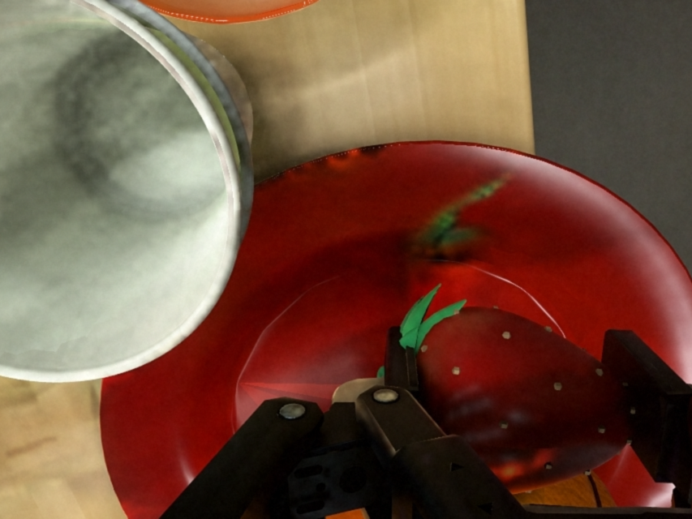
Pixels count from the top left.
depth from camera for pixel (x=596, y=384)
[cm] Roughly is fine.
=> Maybe 13 cm.
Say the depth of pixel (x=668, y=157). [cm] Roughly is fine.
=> It's 125 cm away.
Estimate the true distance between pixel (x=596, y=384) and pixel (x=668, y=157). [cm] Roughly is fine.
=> It comes to 132 cm.
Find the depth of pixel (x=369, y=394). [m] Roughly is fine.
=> 0.11 m, roughly.
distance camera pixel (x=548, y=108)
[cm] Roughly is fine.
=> Maybe 119 cm.
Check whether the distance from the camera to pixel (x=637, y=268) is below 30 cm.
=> yes
